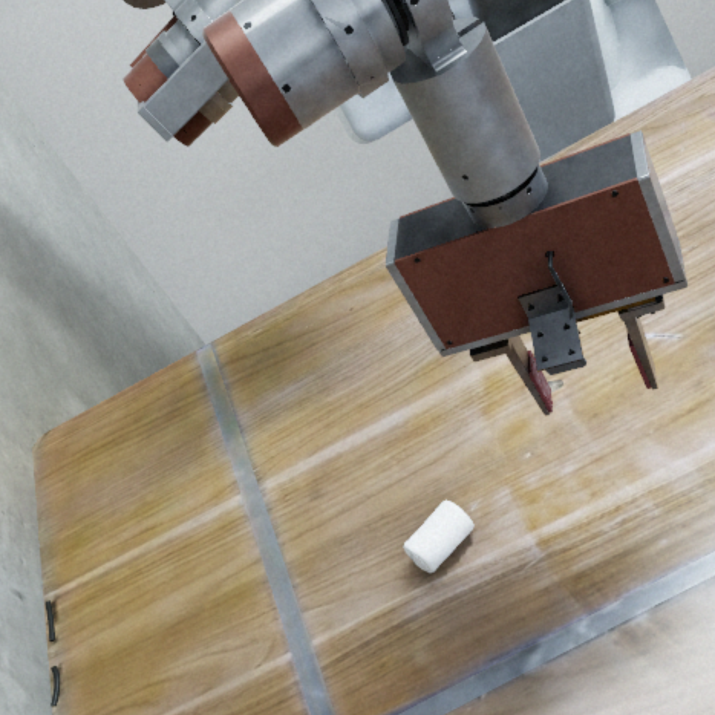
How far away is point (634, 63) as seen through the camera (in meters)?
1.260

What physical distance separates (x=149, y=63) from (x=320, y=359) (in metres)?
0.331

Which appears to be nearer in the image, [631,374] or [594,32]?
[631,374]

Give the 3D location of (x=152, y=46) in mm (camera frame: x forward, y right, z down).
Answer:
(749, -161, -242)

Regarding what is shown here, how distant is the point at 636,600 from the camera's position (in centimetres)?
67.6

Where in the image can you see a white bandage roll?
[452, 530]

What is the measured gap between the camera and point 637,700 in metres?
0.633

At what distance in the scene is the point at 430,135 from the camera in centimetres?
50.2

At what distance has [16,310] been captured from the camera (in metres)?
1.192

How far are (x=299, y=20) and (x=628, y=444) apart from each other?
45.7 centimetres

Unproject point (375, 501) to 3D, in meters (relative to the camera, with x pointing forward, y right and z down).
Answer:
(0.814, 0.016, 0.124)

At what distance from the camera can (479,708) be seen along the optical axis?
668mm

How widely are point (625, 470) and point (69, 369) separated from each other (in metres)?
0.794

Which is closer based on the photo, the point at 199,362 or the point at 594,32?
the point at 199,362

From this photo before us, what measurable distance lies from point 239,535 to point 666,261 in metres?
0.463

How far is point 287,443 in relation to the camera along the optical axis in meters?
0.894

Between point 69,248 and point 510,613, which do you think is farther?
point 69,248

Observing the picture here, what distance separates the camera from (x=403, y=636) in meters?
0.724
